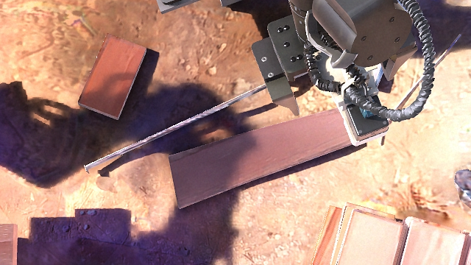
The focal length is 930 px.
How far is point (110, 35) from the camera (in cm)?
136.3
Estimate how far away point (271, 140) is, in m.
1.340
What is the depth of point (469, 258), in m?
1.114
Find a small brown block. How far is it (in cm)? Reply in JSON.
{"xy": [108, 97], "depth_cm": 134.3}
